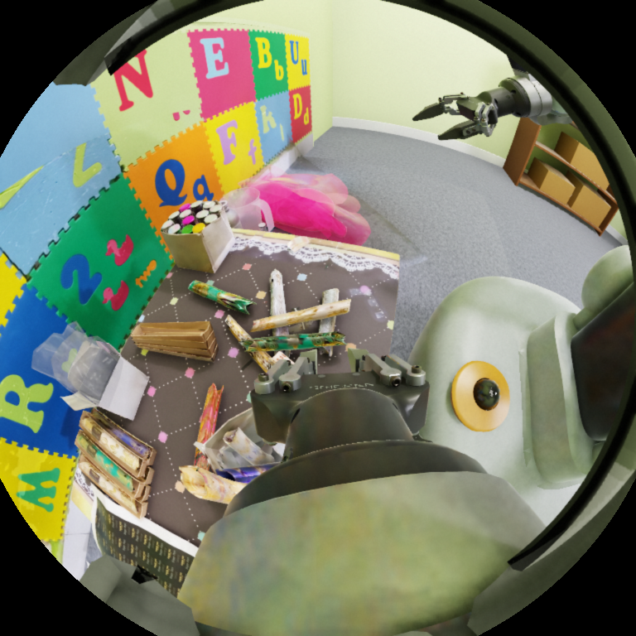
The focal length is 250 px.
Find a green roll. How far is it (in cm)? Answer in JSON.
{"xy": [250, 344], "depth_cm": 29.4}
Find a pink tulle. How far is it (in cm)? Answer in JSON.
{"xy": [293, 202], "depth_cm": 70.2}
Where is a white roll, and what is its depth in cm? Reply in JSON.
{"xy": [274, 285], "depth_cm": 34.4}
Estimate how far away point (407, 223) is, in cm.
83.8
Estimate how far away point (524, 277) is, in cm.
70.2
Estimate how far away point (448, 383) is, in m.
0.278
